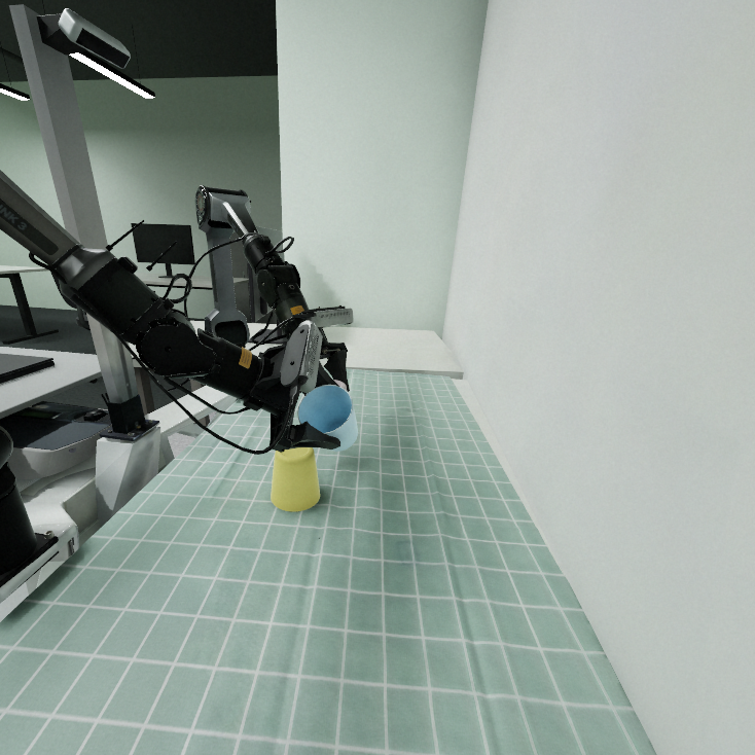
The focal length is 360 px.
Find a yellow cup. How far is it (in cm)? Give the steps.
Location: (299, 488)
Opposite edges: (272, 479), (317, 479)
Apparent size = 317 - 272 = 45 px
Real size ≈ 6.5 cm
Distance = focal length × real size / apparent size = 360 × 6.5 / 45 = 52.0 cm
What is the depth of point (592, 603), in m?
0.39
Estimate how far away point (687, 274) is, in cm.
29.7
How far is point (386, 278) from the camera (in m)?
1.68
